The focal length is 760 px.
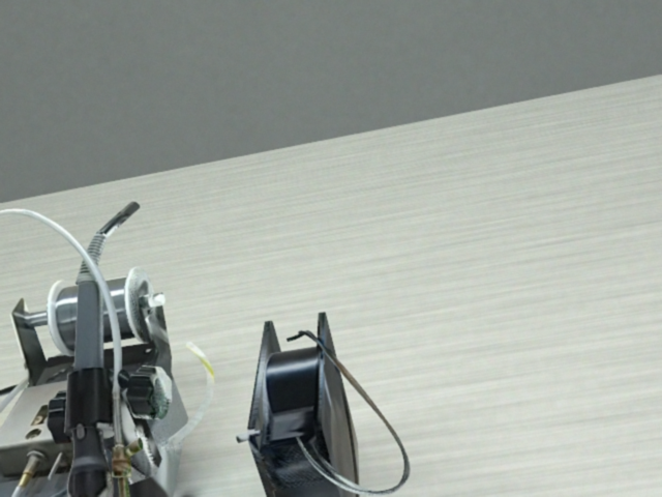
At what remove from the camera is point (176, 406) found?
59.2 centimetres

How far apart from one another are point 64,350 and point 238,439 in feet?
0.776

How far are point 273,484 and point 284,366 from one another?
66 mm

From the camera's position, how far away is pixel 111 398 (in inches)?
16.06

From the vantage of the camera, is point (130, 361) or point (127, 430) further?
point (130, 361)

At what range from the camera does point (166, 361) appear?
1.931ft

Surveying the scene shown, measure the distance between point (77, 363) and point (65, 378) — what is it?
0.591ft

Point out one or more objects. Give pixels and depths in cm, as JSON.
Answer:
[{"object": "solder feeder", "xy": [111, 424], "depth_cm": 40.4}, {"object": "black fan", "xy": [312, 409], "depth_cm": 40.8}]

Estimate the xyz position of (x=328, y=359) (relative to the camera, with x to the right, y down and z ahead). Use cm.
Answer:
(-0.2, 6.8, 46.8)

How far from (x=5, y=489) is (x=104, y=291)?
15.6cm

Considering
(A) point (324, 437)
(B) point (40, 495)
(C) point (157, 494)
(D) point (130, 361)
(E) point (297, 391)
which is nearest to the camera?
(A) point (324, 437)

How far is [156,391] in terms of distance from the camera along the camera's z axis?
418 millimetres

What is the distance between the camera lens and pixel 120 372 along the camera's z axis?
16.12 inches

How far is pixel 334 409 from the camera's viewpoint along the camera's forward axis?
45.5 cm

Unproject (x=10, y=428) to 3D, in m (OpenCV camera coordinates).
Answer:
(-0.208, 0.116, 0.496)

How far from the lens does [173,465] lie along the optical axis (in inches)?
21.88

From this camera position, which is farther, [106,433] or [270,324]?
[270,324]

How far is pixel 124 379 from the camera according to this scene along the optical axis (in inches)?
16.16
